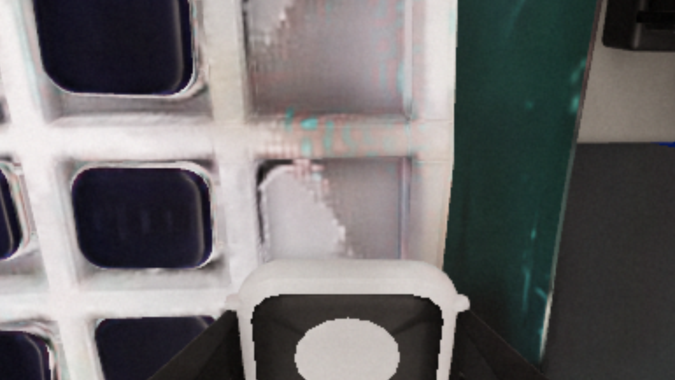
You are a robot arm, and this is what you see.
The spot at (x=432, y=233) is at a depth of 16.7 cm.
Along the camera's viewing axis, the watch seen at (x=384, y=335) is 10.1 cm out.
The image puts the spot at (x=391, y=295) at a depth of 9.8 cm.
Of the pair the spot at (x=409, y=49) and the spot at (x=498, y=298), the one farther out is the spot at (x=498, y=298).
